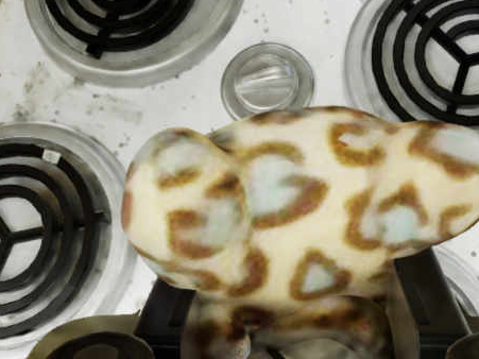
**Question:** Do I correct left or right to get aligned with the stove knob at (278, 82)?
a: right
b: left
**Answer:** b

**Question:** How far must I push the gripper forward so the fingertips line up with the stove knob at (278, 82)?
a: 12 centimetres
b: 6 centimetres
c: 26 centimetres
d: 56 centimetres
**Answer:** c

